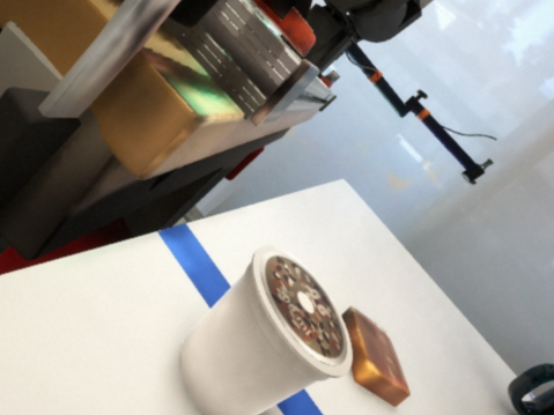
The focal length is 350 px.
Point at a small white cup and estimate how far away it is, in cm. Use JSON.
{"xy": [311, 343], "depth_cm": 10.5}
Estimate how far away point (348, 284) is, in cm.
31.1
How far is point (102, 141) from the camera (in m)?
0.13
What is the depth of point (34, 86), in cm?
12.7
